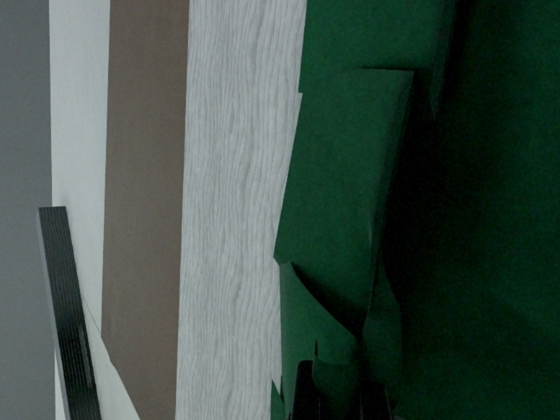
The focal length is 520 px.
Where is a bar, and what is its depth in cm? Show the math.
Pixel: (75, 395)
Opposite edges: (55, 353), (89, 348)
Apparent size = sqrt((89 - 55)^2 + (353 - 348)^2) = 34 px
Real size ≈ 6.7 cm
Distance from the camera = focal length * real size / apparent size = 520 * 6.7 / 34 = 102.5 cm
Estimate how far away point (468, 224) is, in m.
0.141
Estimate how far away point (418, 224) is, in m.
0.156
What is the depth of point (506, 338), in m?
0.134
